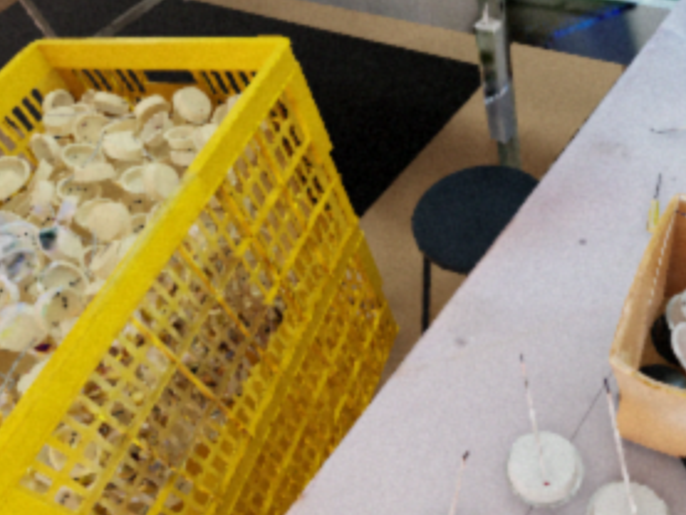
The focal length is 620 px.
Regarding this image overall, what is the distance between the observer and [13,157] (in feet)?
4.267

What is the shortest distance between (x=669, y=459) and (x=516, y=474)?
14.2 centimetres

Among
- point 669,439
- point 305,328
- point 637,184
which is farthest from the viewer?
point 305,328

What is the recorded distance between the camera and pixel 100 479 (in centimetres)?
83.7

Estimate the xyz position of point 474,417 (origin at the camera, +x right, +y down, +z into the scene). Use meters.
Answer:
(0.136, 0.163, 0.612)

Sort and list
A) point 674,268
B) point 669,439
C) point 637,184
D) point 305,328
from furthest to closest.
point 305,328 > point 637,184 > point 674,268 > point 669,439

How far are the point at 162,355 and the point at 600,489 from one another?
2.135ft

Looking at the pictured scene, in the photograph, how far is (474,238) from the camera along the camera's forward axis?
1.245 meters

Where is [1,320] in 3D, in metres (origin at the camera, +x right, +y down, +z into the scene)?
(-0.449, 0.089, 0.901)

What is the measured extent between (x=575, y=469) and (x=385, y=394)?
0.701 feet

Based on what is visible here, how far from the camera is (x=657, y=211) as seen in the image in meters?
0.692

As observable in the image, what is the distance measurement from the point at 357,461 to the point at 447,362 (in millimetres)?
141

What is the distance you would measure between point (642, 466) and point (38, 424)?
0.645 m

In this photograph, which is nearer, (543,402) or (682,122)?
(543,402)

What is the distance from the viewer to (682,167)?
2.408 feet

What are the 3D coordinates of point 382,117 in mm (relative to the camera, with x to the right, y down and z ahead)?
(165, -514, 2356)

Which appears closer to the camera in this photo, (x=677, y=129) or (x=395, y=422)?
(x=395, y=422)

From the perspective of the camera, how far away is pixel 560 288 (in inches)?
26.64

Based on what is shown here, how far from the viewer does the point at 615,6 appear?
1085mm

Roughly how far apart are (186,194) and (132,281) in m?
0.147

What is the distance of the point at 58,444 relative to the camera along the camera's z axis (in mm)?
779

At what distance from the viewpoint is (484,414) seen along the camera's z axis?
610 millimetres

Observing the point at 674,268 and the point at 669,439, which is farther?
the point at 674,268
